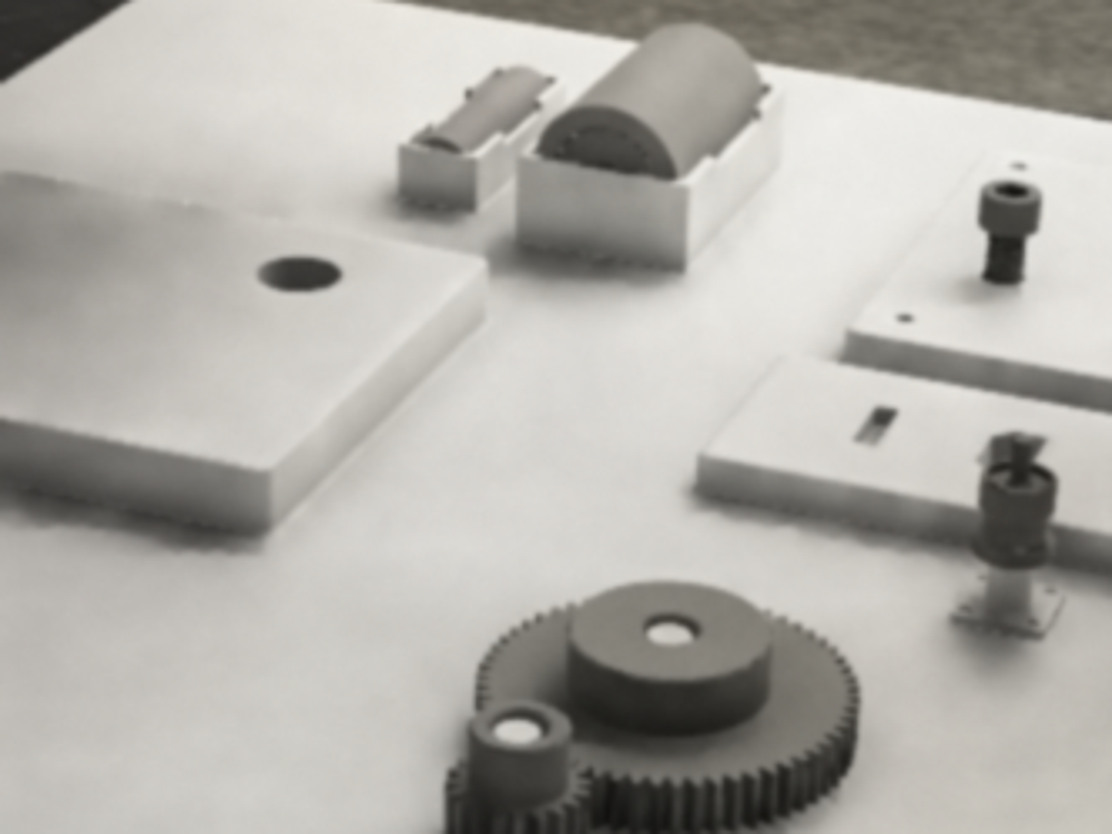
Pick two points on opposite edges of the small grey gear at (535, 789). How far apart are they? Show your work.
True span ≈ 2.3 cm
Edge pixels: (446, 784), (592, 793)
Span in the image = √((592 - 446)² + (793 - 784)²) = 146 px
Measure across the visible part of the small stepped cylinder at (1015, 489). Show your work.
True span ≈ 2.4 cm
Edge pixels: (1011, 569), (1019, 435)
Span in the image = √((1019 - 1011)² + (569 - 435)²) = 134 px
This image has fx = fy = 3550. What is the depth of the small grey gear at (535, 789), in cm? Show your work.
Depth = focal length × true span / span in the image = 3550 × 2.3 / 146 = 55.9 cm
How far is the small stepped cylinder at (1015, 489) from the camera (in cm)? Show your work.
Depth = focal length × true span / span in the image = 3550 × 2.4 / 134 = 63.6 cm
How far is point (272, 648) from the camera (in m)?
0.603
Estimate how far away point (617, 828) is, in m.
0.558
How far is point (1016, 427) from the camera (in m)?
0.678
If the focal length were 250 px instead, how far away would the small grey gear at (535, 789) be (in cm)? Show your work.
Depth = focal length × true span / span in the image = 250 × 2.3 / 146 = 3.9 cm
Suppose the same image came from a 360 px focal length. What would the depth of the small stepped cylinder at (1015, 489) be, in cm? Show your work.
Depth = focal length × true span / span in the image = 360 × 2.4 / 134 = 6.4 cm
